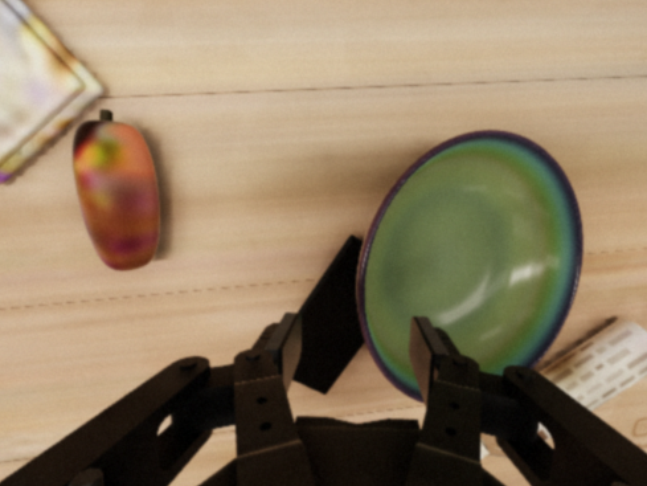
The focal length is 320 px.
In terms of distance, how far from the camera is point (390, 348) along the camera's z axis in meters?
0.229

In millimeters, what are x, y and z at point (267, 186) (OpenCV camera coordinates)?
(-42, -45, 260)

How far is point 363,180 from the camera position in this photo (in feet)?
0.851

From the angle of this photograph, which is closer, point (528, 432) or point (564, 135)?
point (528, 432)

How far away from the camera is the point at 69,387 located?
310 millimetres

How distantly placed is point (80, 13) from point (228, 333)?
0.253 meters

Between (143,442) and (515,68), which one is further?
(515,68)

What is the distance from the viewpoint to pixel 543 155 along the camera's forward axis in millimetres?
211

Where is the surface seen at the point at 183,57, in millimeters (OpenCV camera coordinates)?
(-96, -129, 235)

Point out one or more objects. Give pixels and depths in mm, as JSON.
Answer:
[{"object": "cream rectangular slab", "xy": [33, 77], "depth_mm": 221}, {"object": "white patterned container", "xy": [630, 346], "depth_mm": 265}]

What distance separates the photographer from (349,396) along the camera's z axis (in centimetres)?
32.0

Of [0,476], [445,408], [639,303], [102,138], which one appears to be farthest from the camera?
[0,476]

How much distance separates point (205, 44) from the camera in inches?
9.16

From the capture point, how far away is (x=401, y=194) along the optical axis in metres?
0.216

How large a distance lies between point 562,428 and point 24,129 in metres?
0.320

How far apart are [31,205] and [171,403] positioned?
0.259m

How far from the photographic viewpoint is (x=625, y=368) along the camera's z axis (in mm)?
263

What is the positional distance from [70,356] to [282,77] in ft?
0.970
